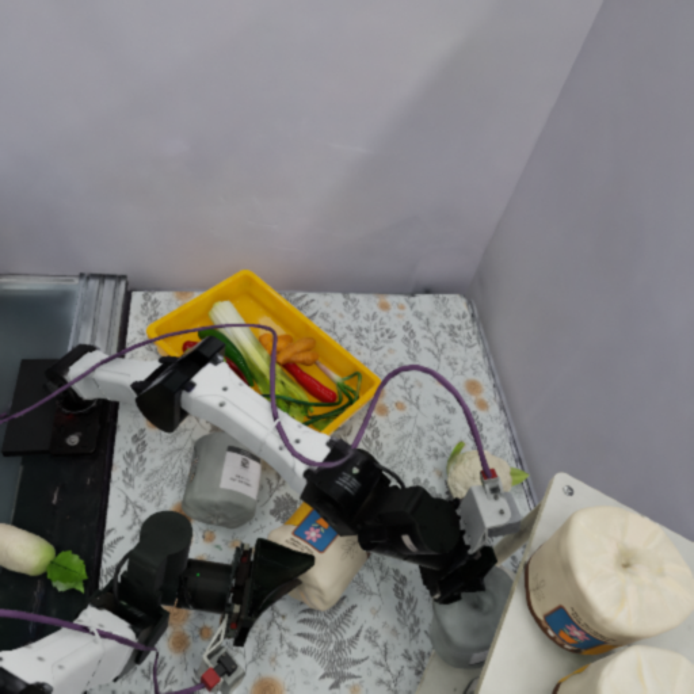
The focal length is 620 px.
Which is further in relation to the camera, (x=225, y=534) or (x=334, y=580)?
(x=225, y=534)

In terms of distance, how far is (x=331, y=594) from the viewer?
0.792 metres

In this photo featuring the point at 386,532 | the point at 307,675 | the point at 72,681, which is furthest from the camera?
the point at 307,675

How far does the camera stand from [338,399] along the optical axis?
1.150 meters

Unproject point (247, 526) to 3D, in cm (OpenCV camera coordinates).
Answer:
(-15.9, 28.6, 98.0)

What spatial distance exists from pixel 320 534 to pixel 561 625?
0.334m

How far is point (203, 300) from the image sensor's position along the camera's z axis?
1.170 m

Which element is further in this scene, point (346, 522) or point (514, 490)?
point (514, 490)

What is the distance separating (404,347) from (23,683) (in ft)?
2.964

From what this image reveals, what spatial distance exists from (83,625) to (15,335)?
2.346ft

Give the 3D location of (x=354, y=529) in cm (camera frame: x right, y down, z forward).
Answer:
(0.8, 20.1, 67.9)

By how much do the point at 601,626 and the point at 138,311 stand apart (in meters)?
0.971

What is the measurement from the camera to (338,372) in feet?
3.874

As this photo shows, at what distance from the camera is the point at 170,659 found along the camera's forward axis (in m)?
0.850

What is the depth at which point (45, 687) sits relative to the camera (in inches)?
18.59

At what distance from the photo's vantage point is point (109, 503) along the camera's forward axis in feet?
3.169

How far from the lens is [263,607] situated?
0.766 m
